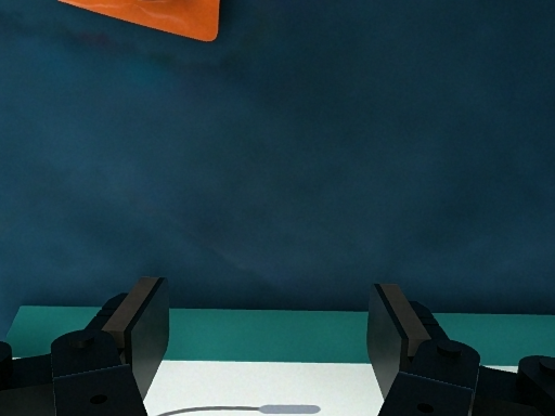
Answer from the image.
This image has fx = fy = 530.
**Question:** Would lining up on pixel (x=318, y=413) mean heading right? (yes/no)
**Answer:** Yes

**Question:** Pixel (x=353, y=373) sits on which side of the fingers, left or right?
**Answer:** Right!

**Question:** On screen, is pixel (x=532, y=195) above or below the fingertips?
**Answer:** Pixel (x=532, y=195) appears above the fingertips in the image.

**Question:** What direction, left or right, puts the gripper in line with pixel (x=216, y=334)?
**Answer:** For pixel (x=216, y=334), it's left.

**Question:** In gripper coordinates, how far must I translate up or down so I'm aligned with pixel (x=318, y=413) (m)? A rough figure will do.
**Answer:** It's 0.05 metres down.

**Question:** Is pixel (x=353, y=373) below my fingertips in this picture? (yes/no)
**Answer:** Yes.

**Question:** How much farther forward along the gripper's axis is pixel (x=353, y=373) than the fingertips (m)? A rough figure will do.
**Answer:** About 0.01 metres, forward only.

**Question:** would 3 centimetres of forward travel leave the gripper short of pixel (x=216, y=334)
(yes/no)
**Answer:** No

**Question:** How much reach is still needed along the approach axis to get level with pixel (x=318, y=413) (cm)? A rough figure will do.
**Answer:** Something like 2 centimetres.

